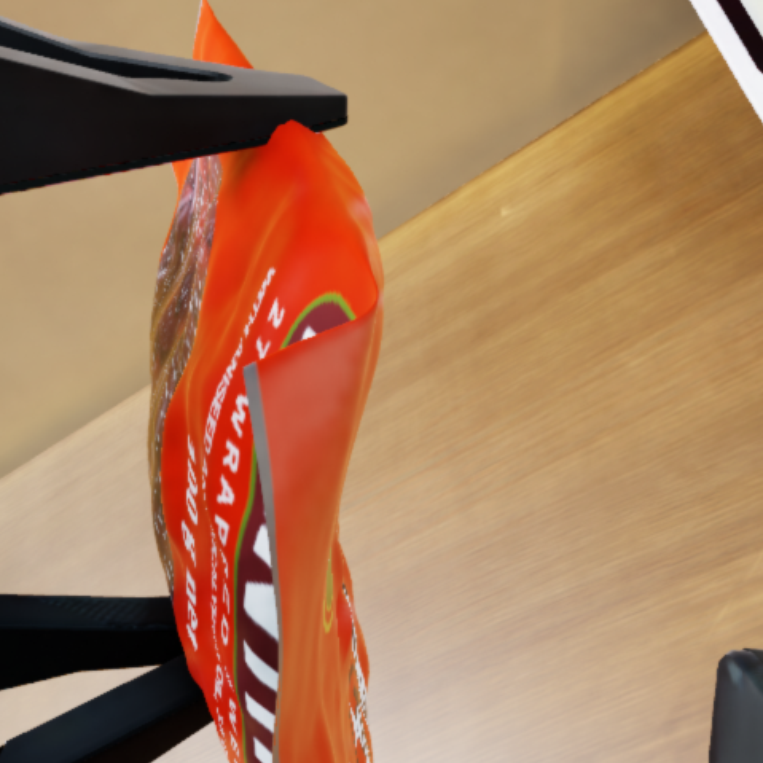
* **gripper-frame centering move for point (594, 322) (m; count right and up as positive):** (0.127, -0.122)
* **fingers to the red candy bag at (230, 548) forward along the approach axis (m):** 0.036
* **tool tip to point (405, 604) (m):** 0.364
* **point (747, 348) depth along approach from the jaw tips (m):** 0.286
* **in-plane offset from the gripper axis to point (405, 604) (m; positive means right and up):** (0.051, -0.215)
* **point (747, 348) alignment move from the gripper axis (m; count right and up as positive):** (0.164, -0.106)
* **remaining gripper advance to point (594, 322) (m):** 0.339
